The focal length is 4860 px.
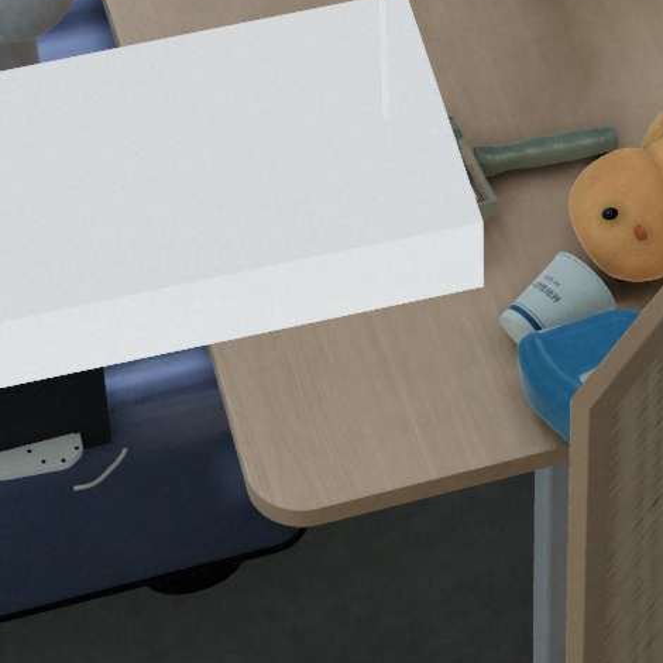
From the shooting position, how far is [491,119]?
453.6 cm

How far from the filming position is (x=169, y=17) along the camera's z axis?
4.622 metres

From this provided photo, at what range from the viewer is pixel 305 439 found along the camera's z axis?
4319mm

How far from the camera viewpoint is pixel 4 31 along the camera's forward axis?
4.169m

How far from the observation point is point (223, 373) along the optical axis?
436.6 centimetres

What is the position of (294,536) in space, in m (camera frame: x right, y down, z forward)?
(-0.038, 0.211, 4.996)

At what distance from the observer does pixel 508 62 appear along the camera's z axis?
457.7 centimetres

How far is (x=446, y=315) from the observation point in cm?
439.8

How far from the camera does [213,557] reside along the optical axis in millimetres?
4969

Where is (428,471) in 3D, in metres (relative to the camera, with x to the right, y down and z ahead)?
(0.085, 0.124, 4.294)

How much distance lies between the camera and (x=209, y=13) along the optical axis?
4.624m

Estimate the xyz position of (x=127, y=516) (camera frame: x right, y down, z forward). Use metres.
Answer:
(-0.204, 0.185, 4.868)
